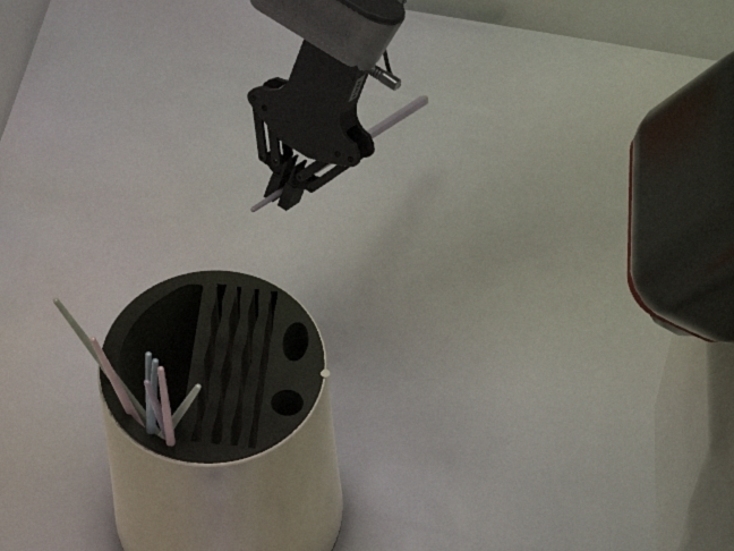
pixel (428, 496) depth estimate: 1.53 m
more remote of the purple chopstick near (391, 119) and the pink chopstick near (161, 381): the purple chopstick
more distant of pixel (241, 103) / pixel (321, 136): pixel (241, 103)
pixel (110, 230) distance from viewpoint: 1.66 m
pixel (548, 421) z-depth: 1.57 m
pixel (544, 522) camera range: 1.52 m
